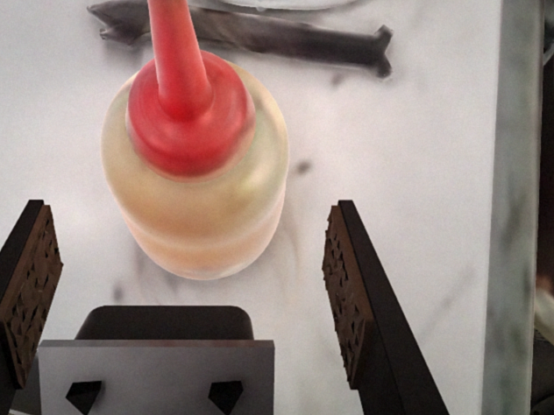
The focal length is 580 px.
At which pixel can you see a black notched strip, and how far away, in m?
[274, 35], 0.274 m

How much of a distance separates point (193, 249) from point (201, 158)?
0.047m

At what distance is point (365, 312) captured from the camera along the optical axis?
0.438 ft

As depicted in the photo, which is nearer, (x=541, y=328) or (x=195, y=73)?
(x=195, y=73)

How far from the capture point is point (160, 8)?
101mm

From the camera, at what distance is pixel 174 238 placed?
6.86 inches

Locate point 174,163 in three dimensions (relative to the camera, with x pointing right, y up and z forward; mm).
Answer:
(-27, 11, 148)

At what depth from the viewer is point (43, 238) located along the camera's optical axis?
0.151 metres

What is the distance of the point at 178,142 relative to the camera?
0.143 meters

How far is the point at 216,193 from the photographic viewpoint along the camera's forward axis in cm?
16.2

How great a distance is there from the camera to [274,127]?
0.566 feet

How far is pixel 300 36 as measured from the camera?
0.902ft

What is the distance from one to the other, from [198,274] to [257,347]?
16.2 centimetres

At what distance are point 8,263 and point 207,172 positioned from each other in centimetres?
5.5

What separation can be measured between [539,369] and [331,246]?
2.044ft

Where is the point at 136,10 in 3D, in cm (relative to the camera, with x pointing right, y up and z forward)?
(-6.6, 9.3, 27.0)

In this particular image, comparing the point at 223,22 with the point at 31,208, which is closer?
the point at 31,208

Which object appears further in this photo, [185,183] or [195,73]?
[185,183]
